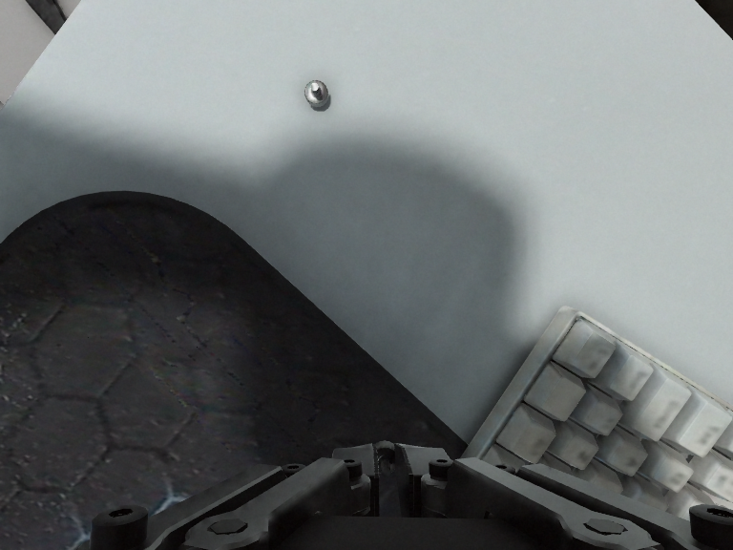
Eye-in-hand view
The distance between the lens and the point at (709, 79) is 20.6 cm.
The point at (709, 79) and the point at (480, 3) sit about 11.8 cm from each other.
From the viewpoint of this photo, the point at (328, 283) is 21.3 cm away.
